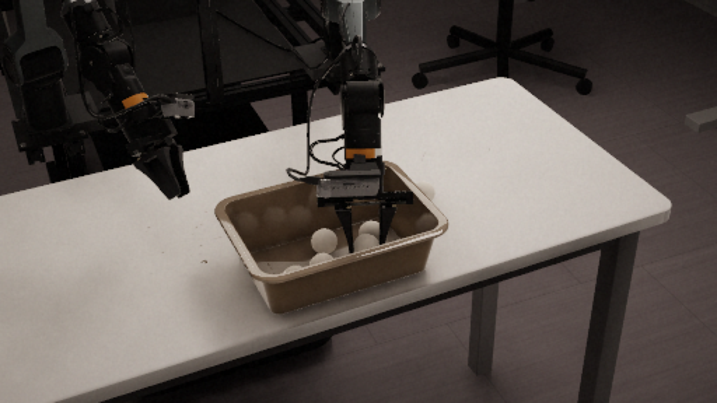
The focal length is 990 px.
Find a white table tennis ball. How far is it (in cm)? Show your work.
Position in the image: (322, 244)
Edge pixels: (310, 240), (337, 240)
Apparent size = 337 − 310 = 27 px
True size ≈ 4.1 cm
Depth = focal length × true size / apparent size = 990 × 4.1 / 27 = 150.3 cm
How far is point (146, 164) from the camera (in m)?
1.455
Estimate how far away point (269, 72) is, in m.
2.060
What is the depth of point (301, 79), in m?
2.045
